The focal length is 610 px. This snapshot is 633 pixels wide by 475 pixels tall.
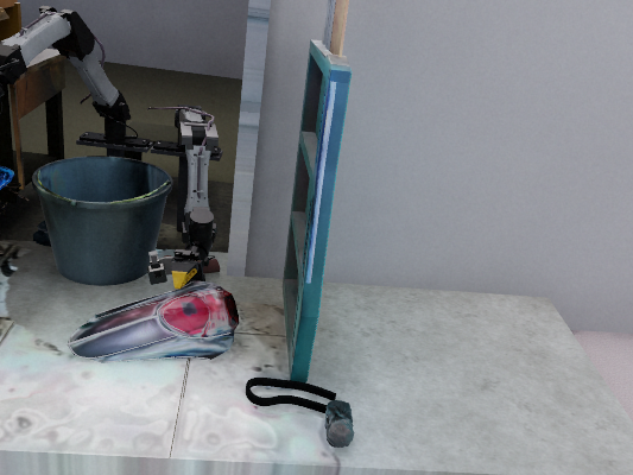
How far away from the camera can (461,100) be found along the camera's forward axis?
1.59 metres

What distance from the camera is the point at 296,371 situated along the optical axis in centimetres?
132.7

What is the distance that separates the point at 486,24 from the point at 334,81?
634mm

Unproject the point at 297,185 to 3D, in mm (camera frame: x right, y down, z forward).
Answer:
(-48, -131, 1551)

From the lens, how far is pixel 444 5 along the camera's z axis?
1.49 metres

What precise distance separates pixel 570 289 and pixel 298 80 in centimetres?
104.7

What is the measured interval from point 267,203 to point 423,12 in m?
0.62

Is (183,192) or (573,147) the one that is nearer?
(573,147)

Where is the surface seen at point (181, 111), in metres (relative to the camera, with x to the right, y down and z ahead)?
(-0.396, -0.370, 1.803)

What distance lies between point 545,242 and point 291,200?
762 millimetres

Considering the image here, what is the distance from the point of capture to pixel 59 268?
1610 millimetres

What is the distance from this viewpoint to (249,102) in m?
1.53

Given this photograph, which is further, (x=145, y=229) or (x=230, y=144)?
(x=230, y=144)

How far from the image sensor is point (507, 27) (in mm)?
1521

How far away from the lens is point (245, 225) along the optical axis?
5.462 feet

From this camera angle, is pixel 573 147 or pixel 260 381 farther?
pixel 573 147

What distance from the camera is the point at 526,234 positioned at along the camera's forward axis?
1.77 m

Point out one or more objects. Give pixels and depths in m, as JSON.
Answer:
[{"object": "black strap", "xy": [297, 401], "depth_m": 1.276}, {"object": "teal door", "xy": [315, 190], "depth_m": 1.166}, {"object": "dark round bucket", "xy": [100, 207], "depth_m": 1.454}]
